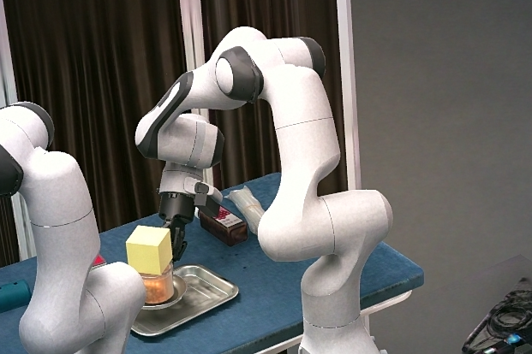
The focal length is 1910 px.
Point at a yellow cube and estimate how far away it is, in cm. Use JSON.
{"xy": [149, 244], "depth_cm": 385.3}
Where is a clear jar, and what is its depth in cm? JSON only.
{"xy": [161, 293], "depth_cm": 389.8}
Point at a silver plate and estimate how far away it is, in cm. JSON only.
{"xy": [181, 288], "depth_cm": 395.3}
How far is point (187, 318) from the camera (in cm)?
390.3
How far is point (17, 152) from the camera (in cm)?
319.7
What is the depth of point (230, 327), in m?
3.90
